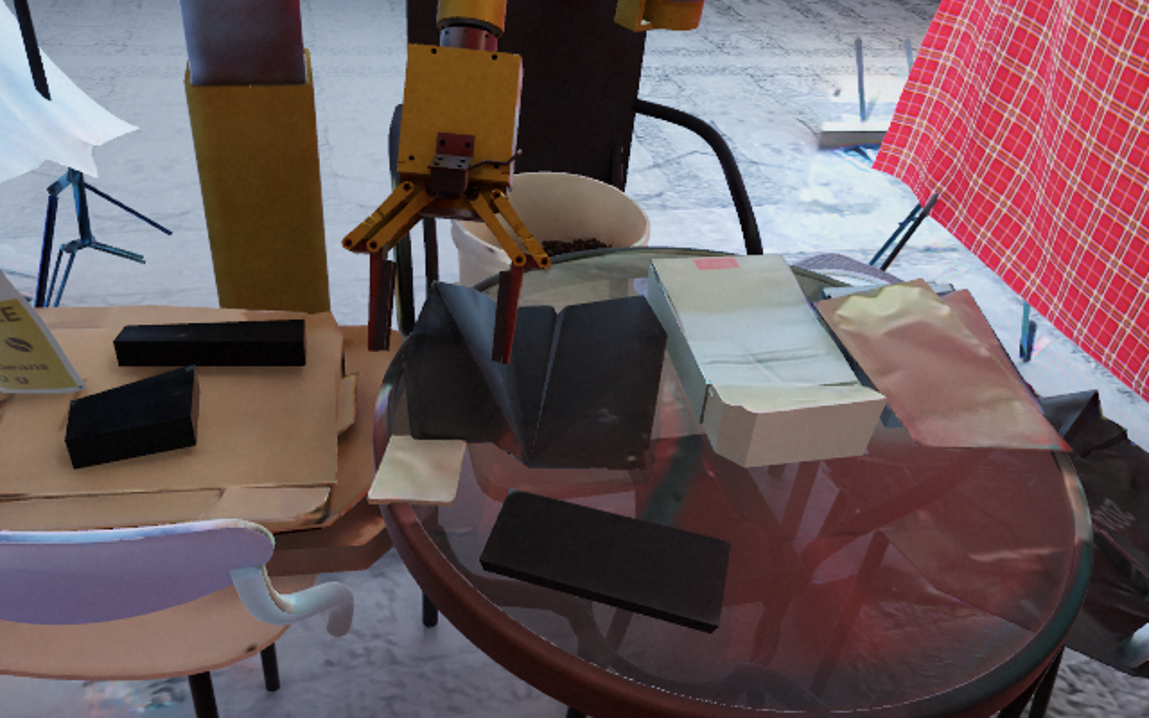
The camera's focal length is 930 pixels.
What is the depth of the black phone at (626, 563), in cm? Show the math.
True span ≈ 16.5 cm
Opposite edges: (492, 530), (724, 588)
Apparent span = √((724 − 492)² + (588 − 530)²) = 239 px
Depth = focal length × true span / apparent span = 930 × 16.5 / 239 = 64.2 cm
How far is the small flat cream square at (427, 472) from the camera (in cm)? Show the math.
True span ≈ 6.1 cm
Opposite edges: (379, 468), (459, 476)
Apparent span = √((459 − 379)² + (476 − 468)²) = 80 px
Depth = focal length × true span / apparent span = 930 × 6.1 / 80 = 70.9 cm
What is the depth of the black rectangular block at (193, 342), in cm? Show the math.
True span ≈ 19.2 cm
Opposite edges: (113, 342), (306, 342)
Apparent span = 306 − 113 = 193 px
Depth = focal length × true span / apparent span = 930 × 19.2 / 193 = 92.5 cm
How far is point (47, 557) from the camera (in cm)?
59.4
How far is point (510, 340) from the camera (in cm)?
68.6
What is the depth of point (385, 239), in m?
0.679
